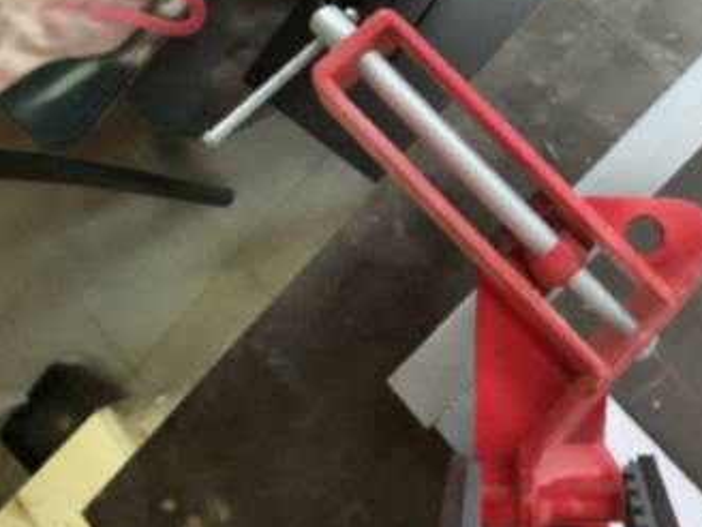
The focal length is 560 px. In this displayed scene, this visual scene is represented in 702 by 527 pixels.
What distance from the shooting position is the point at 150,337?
150.3cm

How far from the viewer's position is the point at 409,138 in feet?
2.877

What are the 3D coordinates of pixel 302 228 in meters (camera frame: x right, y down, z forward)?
(-0.074, -0.098, 1.339)

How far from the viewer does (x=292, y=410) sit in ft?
1.112

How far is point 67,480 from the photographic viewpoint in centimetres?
115.3

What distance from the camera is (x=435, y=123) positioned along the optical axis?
0.123m

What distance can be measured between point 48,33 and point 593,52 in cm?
81.5

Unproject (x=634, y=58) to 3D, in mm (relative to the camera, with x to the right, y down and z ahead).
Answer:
(147, -104, 249)

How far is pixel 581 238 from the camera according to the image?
0.123 metres

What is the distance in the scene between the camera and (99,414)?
1127mm

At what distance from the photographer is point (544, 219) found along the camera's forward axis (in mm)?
125

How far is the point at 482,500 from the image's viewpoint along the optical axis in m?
0.127

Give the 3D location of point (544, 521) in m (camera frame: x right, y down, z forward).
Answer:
(0.044, 0.052, 0.126)
